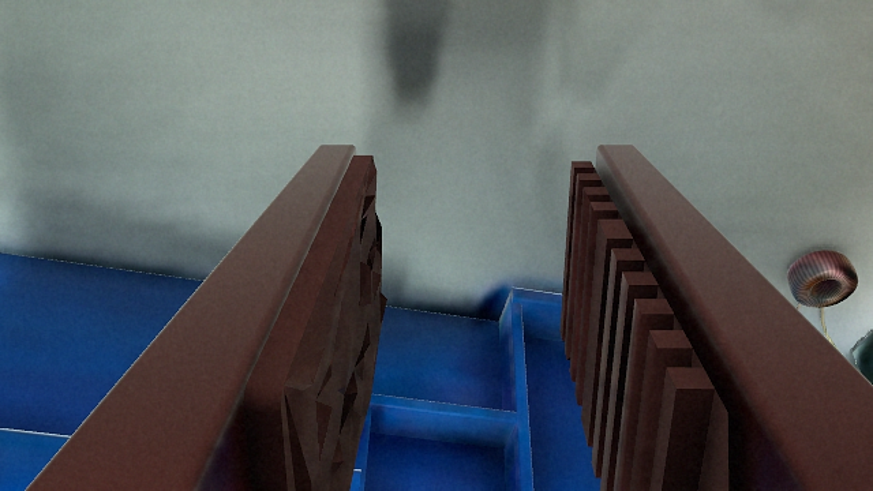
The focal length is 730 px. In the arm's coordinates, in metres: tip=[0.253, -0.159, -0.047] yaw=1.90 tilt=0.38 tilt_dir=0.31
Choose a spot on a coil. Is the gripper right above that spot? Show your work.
Coil: pixel (816, 284)
Where the gripper would land: (473, 22)
Gap right in the image ≈ 0.072 m
Gap up in the image ≈ -0.057 m
Image right, in the arm's axes = (cos(yaw), sin(yaw)) = (cos(1.90), sin(1.90)) = (-0.323, 0.946)
Image up, in the arm's axes = (-sin(yaw), cos(yaw)) = (-0.946, -0.323)
Move = gap right * image right + gap up * image up = 0.072 * (-0.323, 0.946) + (-0.057) * (-0.946, -0.323) = (0.031, 0.087) m
Goal = tip + move = (0.253, -0.159) + (0.031, 0.087) = (0.284, -0.072) m
Distance to move = sqrt(0.031^2 + 0.087^2) = 0.092 m
Lined up (within 0.02 m)? 0.092 >= 0.02, so no
